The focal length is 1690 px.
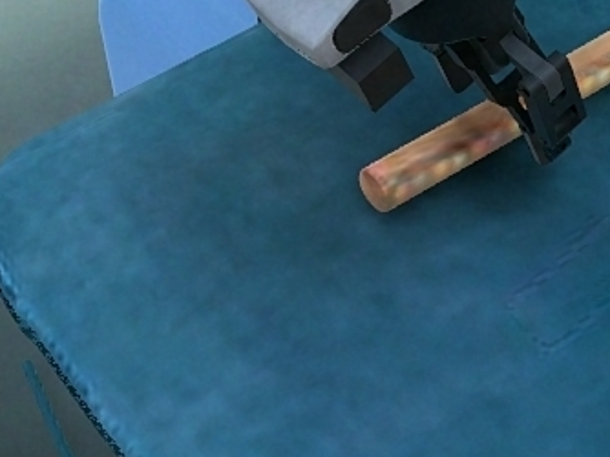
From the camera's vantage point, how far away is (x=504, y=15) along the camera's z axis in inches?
31.67

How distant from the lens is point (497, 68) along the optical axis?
2.724ft

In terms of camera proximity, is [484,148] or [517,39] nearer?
[517,39]

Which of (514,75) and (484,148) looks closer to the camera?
(514,75)

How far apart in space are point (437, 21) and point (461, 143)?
12.4cm

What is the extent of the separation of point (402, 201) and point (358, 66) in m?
0.150

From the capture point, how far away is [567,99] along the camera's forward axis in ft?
2.704

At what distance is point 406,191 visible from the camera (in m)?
0.890

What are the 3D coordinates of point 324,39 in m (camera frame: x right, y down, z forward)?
(0.009, -0.084, 0.746)

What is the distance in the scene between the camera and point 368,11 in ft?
2.466

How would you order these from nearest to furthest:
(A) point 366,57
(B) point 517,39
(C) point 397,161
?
(A) point 366,57 < (B) point 517,39 < (C) point 397,161

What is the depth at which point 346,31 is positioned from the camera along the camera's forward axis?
750mm

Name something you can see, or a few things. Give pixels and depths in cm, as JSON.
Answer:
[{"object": "wooden rolling stick", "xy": [437, 165], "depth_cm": 89.6}]

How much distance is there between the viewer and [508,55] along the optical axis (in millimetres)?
817

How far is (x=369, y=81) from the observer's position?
76.0cm

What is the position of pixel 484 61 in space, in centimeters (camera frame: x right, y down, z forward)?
(8.9, -8.3, 83.4)

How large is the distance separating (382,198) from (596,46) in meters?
0.158
